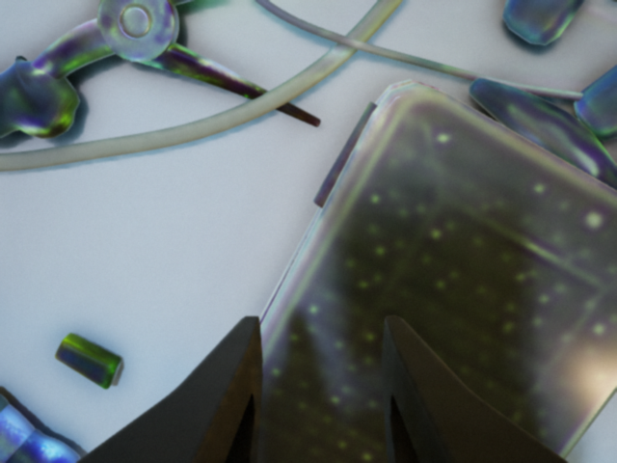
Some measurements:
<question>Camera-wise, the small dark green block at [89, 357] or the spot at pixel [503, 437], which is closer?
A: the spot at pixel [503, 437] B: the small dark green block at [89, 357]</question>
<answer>A</answer>
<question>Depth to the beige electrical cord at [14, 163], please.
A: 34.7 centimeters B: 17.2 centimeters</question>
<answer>B</answer>
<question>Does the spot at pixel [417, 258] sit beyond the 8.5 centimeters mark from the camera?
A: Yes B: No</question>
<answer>A</answer>
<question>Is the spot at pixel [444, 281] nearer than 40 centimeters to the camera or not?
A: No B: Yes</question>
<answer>B</answer>
